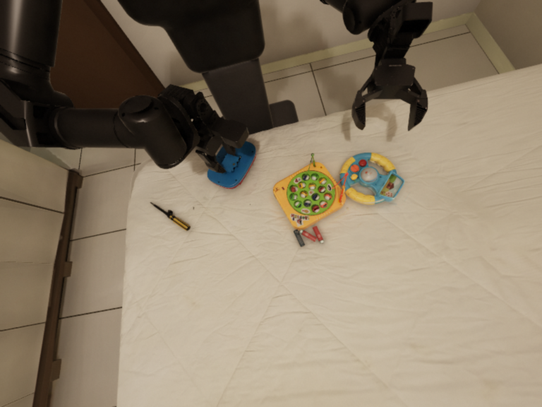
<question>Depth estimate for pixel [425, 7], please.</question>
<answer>36.2 cm.</answer>
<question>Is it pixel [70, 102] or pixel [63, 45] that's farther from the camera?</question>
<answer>Pixel [63, 45].</answer>
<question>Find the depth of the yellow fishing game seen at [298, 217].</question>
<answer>60.7 cm.</answer>
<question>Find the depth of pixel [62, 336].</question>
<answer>127.9 cm.</answer>
